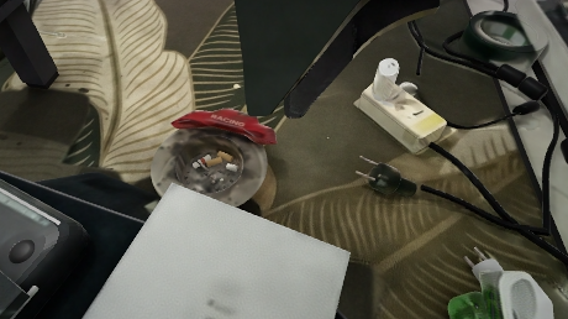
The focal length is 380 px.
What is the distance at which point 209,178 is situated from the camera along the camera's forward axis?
0.479m

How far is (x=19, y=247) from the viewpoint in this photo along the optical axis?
0.648 ft

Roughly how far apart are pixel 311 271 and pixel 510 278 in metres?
0.268

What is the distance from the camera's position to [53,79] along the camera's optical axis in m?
0.600

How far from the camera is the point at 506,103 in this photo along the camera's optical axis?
0.607m

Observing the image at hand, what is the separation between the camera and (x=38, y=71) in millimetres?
560

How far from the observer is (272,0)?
0.554ft

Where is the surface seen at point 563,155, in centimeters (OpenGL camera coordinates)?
(36.3, 0.8, -54.8)

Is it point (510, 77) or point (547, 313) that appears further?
point (510, 77)

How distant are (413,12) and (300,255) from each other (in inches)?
6.64

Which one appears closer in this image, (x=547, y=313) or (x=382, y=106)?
(x=547, y=313)

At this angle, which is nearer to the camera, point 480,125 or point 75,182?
point 75,182

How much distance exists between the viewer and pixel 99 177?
469 mm

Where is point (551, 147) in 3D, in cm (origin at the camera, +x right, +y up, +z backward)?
(34.3, 1.7, -53.9)

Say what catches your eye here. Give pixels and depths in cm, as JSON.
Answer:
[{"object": "dark green tape roll", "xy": [480, 42], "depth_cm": 63.4}, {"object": "round ashtray", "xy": [172, 163], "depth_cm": 45.5}, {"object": "black power plug", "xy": [384, 176], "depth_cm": 47.2}, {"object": "white power strip", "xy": [389, 115], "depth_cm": 53.9}]

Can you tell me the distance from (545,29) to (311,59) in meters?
0.668

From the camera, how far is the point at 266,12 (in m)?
0.172

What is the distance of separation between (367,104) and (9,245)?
47.0 centimetres
